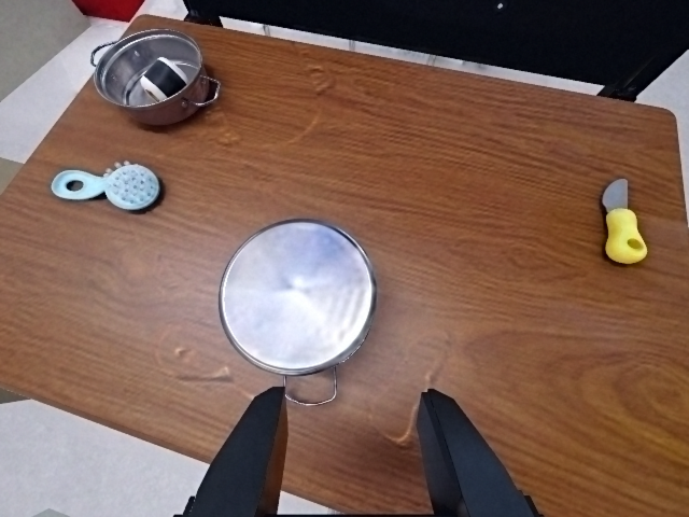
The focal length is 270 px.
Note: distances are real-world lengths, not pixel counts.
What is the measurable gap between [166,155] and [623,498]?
443 mm

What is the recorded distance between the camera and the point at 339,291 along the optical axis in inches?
6.04

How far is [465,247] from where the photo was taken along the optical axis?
0.231m

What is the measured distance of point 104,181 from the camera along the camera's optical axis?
249mm

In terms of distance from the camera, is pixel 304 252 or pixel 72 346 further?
pixel 72 346

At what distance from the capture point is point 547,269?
0.224 m

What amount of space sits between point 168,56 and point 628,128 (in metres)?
0.475

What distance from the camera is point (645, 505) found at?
174mm

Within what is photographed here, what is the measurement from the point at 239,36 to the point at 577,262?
0.417m

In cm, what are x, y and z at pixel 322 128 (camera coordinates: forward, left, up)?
(27.3, 2.2, 12.9)

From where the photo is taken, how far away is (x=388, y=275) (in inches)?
8.86

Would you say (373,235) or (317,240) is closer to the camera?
(317,240)

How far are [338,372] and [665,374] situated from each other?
0.236m

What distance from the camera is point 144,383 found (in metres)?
0.203

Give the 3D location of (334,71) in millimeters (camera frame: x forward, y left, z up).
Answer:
(297, 11, 202)

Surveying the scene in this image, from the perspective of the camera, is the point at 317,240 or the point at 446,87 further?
the point at 446,87

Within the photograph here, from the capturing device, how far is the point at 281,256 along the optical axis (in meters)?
0.160
